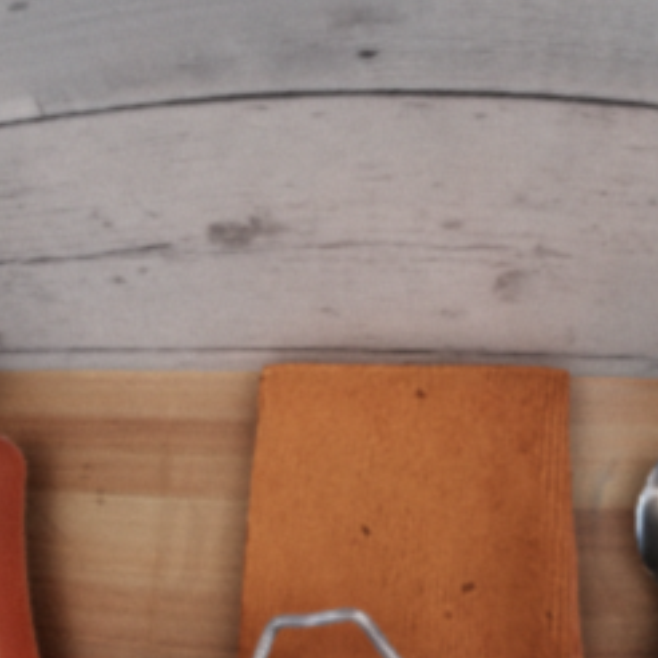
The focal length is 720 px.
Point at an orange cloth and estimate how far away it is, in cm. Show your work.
Pixel: (456, 557)
Edge pixels: (249, 518), (571, 518)
Apparent span = 571 - 249 = 322 px
True span ~ 9.7 cm
Distance = focal length * true span / apparent span = 720 * 9.7 / 322 = 21.7 cm
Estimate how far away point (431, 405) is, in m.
0.227
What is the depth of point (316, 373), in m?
0.231
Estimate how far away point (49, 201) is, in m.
0.168
